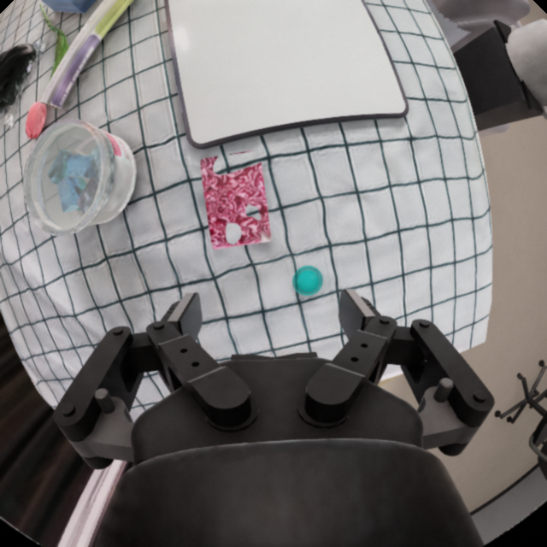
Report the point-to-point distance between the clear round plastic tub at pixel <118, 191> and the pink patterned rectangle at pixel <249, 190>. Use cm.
12.0
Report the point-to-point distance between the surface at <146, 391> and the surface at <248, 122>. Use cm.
32.6
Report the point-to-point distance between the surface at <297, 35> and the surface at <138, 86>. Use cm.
17.1
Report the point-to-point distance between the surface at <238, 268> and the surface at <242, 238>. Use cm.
2.9
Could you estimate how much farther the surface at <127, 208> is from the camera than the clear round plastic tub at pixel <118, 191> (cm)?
3.4
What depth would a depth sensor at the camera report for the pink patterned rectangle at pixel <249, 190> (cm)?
22.8
